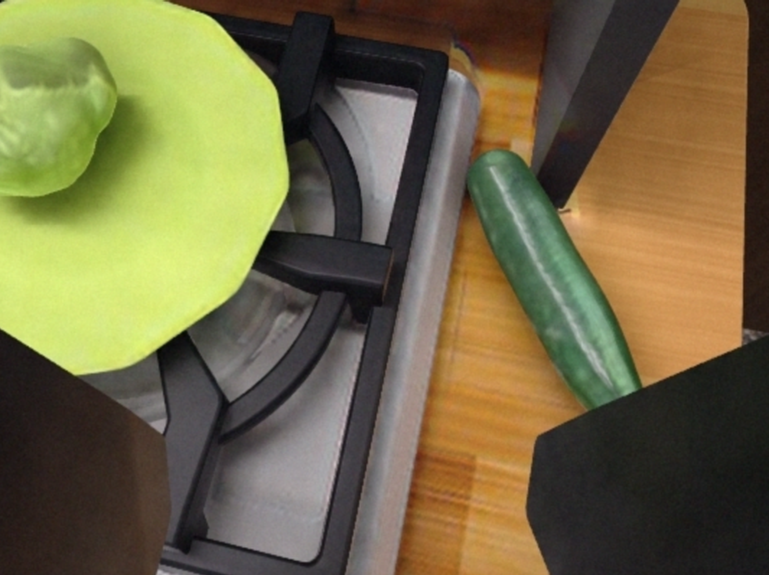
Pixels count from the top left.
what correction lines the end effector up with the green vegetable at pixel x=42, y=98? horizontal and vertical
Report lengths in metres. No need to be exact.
0.06 m to the left, 0.03 m up
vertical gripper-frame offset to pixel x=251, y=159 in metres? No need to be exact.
0.02 m up
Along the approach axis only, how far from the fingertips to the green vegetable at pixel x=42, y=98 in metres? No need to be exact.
0.07 m
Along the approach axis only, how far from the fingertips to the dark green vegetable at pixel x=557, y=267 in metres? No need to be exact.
0.09 m
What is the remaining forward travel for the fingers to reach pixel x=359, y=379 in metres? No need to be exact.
0.06 m
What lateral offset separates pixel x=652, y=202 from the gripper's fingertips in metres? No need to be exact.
0.09 m to the right
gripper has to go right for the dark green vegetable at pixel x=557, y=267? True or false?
true
